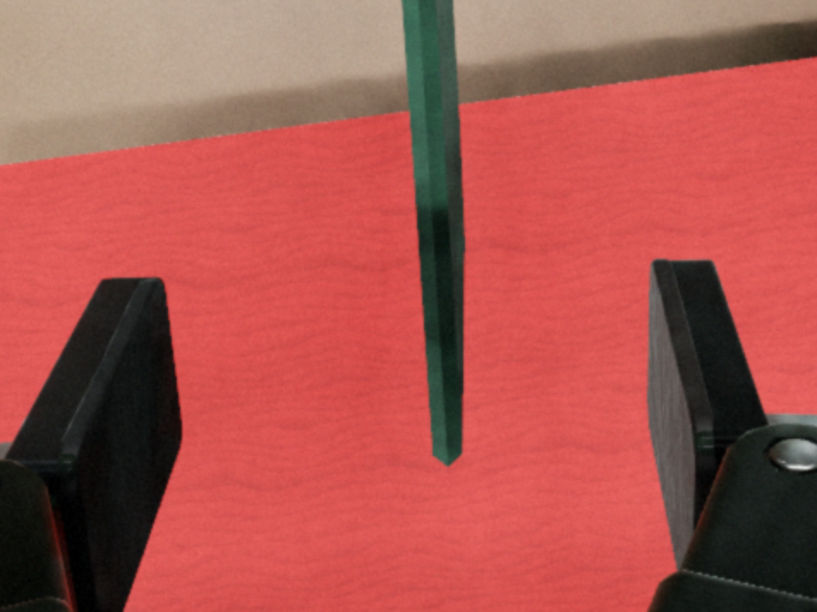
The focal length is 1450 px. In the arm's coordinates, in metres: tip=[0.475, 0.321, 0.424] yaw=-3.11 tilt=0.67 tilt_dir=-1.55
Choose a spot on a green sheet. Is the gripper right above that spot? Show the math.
Green sheet: at (443, 379)
Going straight down, the gripper lands at: (462, 513)
Offset right in the image ≈ 0.003 m
Offset up in the image ≈ -0.001 m
Image right, in the arm's axes = (cos(yaw), sin(yaw)) = (cos(-3.11), sin(-3.11)) = (-1.000, -0.032)
Image up, in the arm's axes = (-sin(yaw), cos(yaw)) = (0.032, -1.000)
Move = offset right × image right + offset up × image up = 0.003 × (-1.000, -0.032) + (-0.001) × (0.032, -1.000) = (-0.003, 0.001) m
New position = tip + move = (0.475, 0.321) + (-0.003, 0.001) = (0.472, 0.322) m
Length of the move = √((-0.003)² + 0.001²) = 0.003 m
Lined up (within 0.02 m)? 0.003 < 0.02, so yes
